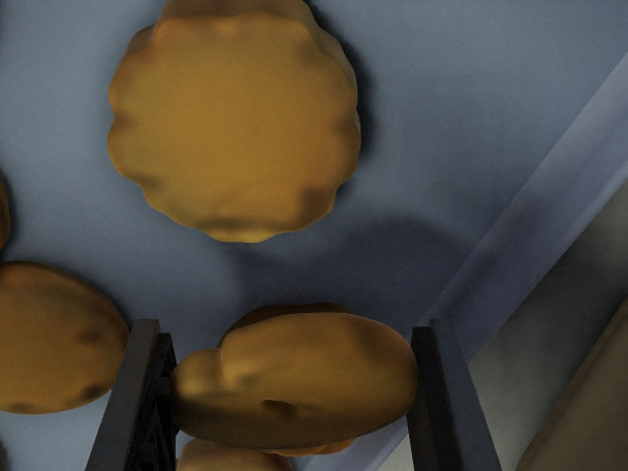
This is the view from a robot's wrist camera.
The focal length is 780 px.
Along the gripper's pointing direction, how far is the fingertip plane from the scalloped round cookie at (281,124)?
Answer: 0.021 m
